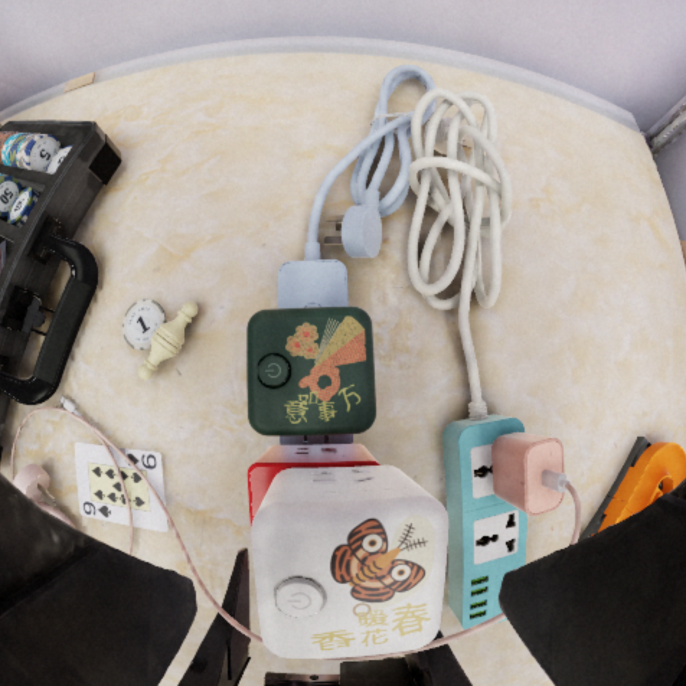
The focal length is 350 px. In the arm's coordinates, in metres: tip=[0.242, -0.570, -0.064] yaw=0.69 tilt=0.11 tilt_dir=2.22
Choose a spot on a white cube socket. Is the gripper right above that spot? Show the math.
White cube socket: at (350, 591)
Where the gripper would land: (350, 571)
Error right in the image ≈ 0.000 m
Error up in the image ≈ -0.006 m
Image right, in the arm's axes = (cos(yaw), sin(yaw)) = (cos(0.69), sin(0.69)) = (0.771, 0.637)
Image up, in the arm's axes = (-sin(yaw), cos(yaw)) = (-0.637, 0.771)
Move = error right × image right + error up × image up = 0.000 × (0.771, 0.637) + (-0.006) × (-0.637, 0.771) = (0.004, -0.005) m
Target = tip + move = (0.242, -0.570) + (0.004, -0.005) = (0.246, -0.575) m
Distance to move = √(0.004² + (-0.005)²) = 0.006 m
Lined up (within 0.02 m)? 0.006 < 0.02, so yes
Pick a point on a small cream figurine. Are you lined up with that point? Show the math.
Small cream figurine: at (170, 345)
Where the gripper would land: (350, 571)
Error right in the image ≈ -0.114 m
Error up in the image ≈ 0.081 m
Image right, in the arm's axes = (cos(yaw), sin(yaw)) = (cos(0.69), sin(0.69)) = (0.771, 0.637)
Image up, in the arm's axes = (-sin(yaw), cos(yaw)) = (-0.637, 0.771)
Move = error right × image right + error up × image up = -0.114 × (0.771, 0.637) + 0.081 × (-0.637, 0.771) = (-0.139, -0.010) m
Target = tip + move = (0.242, -0.570) + (-0.139, -0.010) = (0.103, -0.580) m
Distance to move = √((-0.139)² + (-0.010)²) = 0.139 m
Lined up (within 0.02 m)? 0.139 ≥ 0.02, so no
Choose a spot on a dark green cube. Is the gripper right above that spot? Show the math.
Dark green cube: at (319, 378)
Where the gripper would land: (350, 571)
Error right in the image ≈ -0.011 m
Error up in the image ≈ 0.058 m
Image right, in the arm's axes = (cos(yaw), sin(yaw)) = (cos(0.69), sin(0.69)) = (0.771, 0.637)
Image up, in the arm's axes = (-sin(yaw), cos(yaw)) = (-0.637, 0.771)
Move = error right × image right + error up × image up = -0.011 × (0.771, 0.637) + 0.058 × (-0.637, 0.771) = (-0.045, 0.038) m
Target = tip + move = (0.242, -0.570) + (-0.045, 0.038) = (0.197, -0.532) m
Distance to move = √((-0.045)² + 0.038²) = 0.059 m
Lined up (within 0.02 m)? 0.059 ≥ 0.02, so no
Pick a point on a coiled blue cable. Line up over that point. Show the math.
Coiled blue cable: at (361, 231)
Where the gripper would land: (350, 571)
Error right in the image ≈ 0.014 m
Error up in the image ≈ 0.152 m
Image right, in the arm's axes = (cos(yaw), sin(yaw)) = (cos(0.69), sin(0.69)) = (0.771, 0.637)
Image up, in the arm's axes = (-sin(yaw), cos(yaw)) = (-0.637, 0.771)
Move = error right × image right + error up × image up = 0.014 × (0.771, 0.637) + 0.152 × (-0.637, 0.771) = (-0.086, 0.126) m
Target = tip + move = (0.242, -0.570) + (-0.086, 0.126) = (0.156, -0.444) m
Distance to move = √((-0.086)² + 0.126²) = 0.153 m
Lined up before moving (within 0.02 m)? 0.153 ≥ 0.02, so no
